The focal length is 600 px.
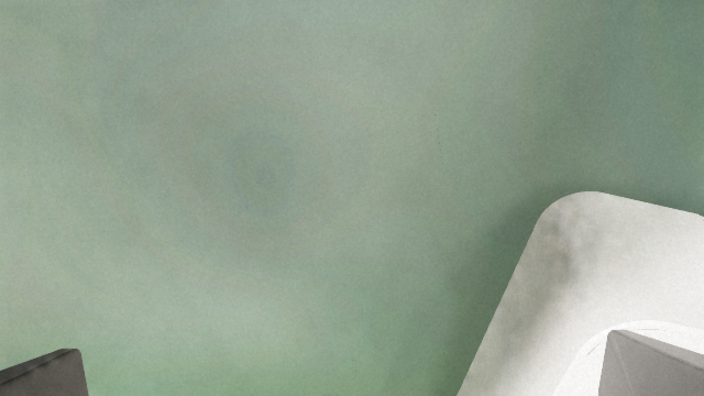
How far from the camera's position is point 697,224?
1.947ft

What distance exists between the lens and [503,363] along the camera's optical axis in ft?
2.103

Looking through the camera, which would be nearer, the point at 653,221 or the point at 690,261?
the point at 690,261

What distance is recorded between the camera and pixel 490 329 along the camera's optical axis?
711 mm

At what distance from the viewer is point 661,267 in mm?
515

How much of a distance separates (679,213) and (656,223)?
0.153ft

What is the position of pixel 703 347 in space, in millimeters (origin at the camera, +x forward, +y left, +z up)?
(460, -268, -114)

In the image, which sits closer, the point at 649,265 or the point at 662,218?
the point at 649,265

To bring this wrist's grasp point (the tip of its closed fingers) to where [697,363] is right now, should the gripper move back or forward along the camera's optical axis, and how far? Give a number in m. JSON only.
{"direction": "back", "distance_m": 0.026}

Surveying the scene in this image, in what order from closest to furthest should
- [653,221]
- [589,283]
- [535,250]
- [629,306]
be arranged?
[629,306], [589,283], [653,221], [535,250]

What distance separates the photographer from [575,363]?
0.481 metres

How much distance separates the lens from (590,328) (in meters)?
0.475

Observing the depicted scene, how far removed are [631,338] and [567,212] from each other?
528 mm

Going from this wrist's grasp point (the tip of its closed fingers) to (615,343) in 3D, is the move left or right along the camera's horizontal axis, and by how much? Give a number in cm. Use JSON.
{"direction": "right", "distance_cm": 4.4}

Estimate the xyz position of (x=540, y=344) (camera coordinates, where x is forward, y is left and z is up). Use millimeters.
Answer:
(554, -173, -135)

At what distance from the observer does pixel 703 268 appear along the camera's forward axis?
20.75 inches

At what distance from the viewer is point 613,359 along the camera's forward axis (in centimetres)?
9.9

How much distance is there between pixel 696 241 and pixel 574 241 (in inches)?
4.65

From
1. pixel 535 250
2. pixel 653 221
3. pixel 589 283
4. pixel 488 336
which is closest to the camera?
pixel 589 283

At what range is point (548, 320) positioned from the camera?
548 millimetres

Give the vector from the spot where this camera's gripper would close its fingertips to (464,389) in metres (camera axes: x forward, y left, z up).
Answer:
(0.655, -0.143, -0.212)

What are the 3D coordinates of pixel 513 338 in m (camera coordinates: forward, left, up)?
(0.628, -0.168, -0.146)

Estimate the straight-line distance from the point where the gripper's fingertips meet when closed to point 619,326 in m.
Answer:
0.415

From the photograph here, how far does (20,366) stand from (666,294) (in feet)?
1.637

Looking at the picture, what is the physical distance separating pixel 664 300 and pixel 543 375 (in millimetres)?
122

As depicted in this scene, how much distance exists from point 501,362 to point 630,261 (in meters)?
0.198

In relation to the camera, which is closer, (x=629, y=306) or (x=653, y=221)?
(x=629, y=306)
